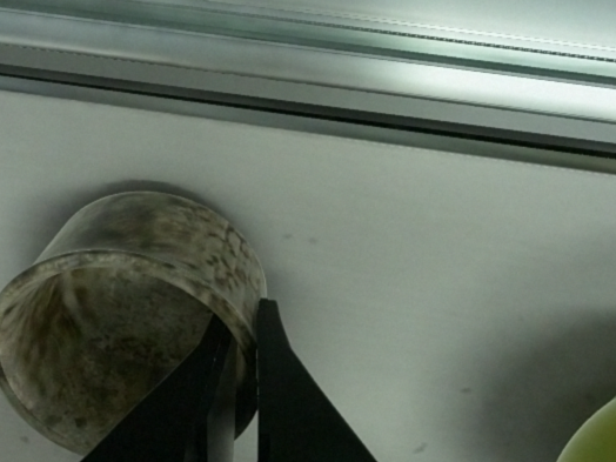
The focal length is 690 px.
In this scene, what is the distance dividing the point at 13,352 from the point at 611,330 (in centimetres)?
17.4

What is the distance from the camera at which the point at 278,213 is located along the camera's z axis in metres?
0.207

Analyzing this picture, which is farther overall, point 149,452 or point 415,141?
point 415,141

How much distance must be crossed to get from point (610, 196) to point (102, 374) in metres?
0.158

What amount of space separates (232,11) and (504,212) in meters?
0.095

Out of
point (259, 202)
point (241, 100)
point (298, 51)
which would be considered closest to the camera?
point (298, 51)

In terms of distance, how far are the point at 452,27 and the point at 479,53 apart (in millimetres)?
15

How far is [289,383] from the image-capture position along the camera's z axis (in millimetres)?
154

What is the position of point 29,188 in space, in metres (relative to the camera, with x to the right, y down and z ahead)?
(-0.085, -0.013, 0.211)

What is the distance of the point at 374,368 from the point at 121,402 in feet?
0.266

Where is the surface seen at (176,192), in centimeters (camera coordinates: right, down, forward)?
(-3.9, -1.2, 20.6)

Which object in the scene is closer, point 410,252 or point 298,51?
point 298,51

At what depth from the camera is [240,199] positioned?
0.674 feet

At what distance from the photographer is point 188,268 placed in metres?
0.167

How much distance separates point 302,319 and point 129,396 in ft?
0.191

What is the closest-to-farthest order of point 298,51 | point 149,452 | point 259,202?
point 149,452, point 298,51, point 259,202

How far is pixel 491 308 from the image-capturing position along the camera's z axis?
0.215 meters

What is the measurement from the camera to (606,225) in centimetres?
19.8

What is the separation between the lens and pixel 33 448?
0.265 m

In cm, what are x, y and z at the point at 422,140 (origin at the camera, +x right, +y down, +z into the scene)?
(3.3, -2.6, 19.9)

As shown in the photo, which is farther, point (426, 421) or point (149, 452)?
point (426, 421)

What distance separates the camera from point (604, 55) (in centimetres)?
18.2

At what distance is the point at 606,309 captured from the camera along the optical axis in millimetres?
212
